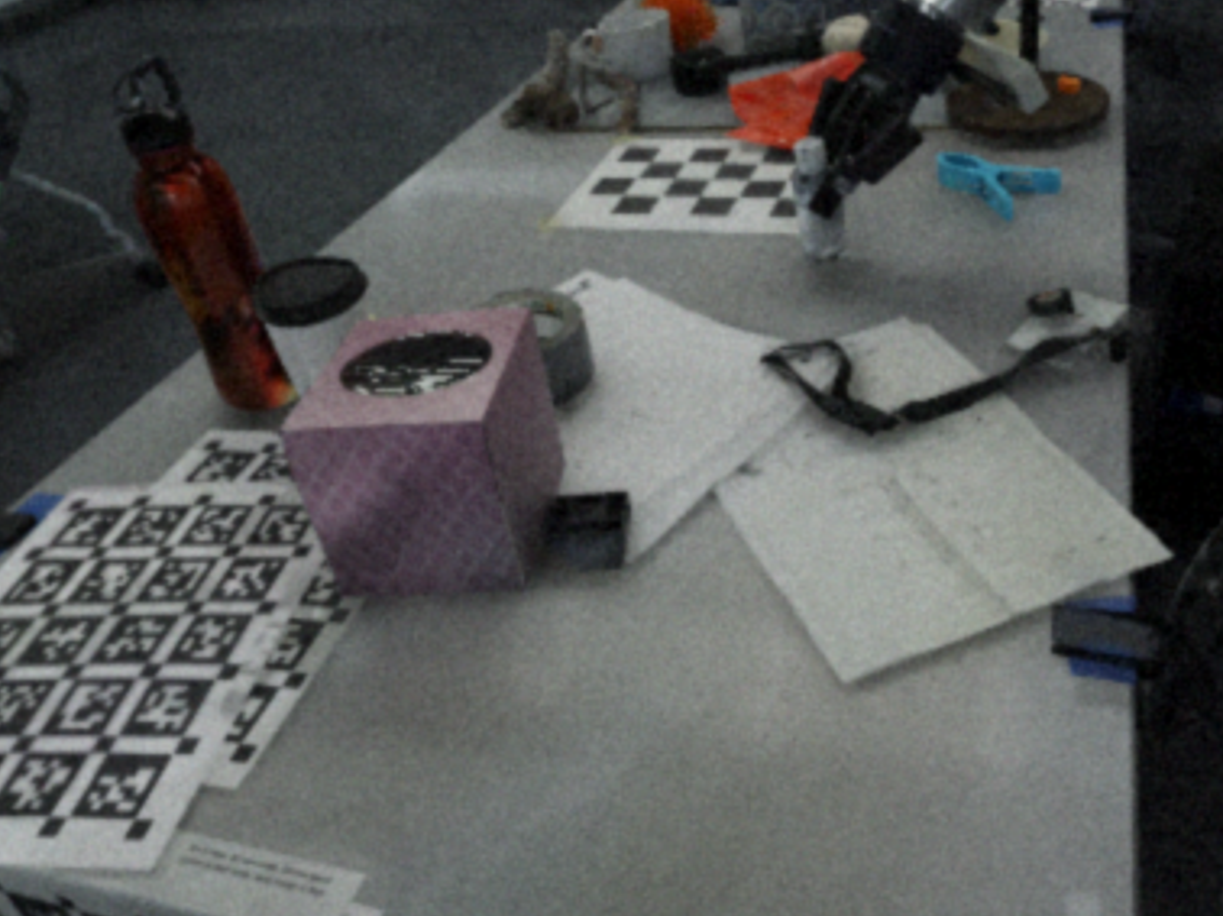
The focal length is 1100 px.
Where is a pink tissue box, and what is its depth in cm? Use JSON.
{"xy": [396, 506], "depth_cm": 61.9}
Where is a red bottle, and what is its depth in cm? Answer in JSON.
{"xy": [173, 208], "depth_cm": 75.6}
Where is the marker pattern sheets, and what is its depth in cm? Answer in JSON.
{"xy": [43, 720], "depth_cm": 60.0}
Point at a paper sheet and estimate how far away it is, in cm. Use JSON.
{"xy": [1033, 532], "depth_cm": 64.3}
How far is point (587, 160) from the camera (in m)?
1.210
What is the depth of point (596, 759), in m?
0.548
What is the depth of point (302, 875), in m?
0.510
